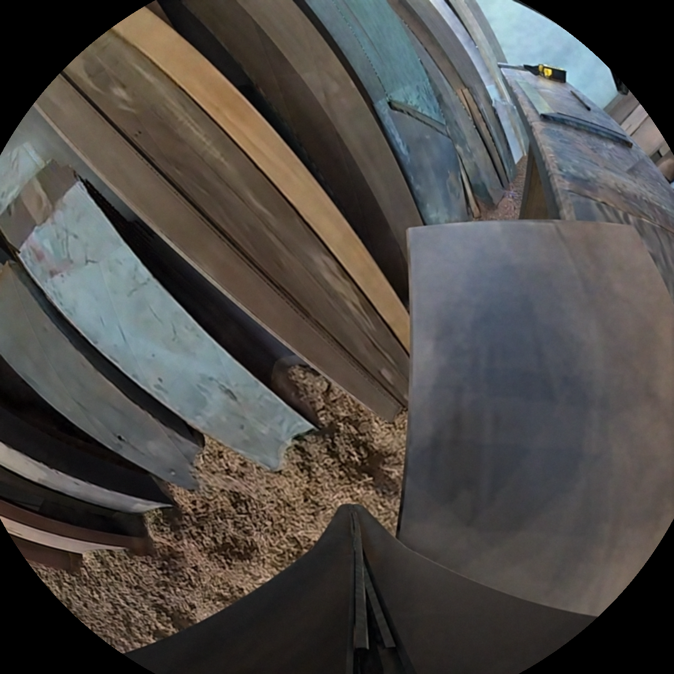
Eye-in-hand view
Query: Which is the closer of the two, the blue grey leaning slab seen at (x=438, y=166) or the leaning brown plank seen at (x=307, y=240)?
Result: The leaning brown plank
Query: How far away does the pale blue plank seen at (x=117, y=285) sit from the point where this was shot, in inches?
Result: 9.8 inches
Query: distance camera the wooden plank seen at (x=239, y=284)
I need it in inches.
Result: 10.2 inches
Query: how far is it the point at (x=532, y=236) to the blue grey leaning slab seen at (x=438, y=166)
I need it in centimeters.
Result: 74.4 centimeters
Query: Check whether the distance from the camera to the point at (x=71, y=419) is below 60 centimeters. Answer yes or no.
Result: Yes
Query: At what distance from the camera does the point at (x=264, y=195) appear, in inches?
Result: 9.3 inches
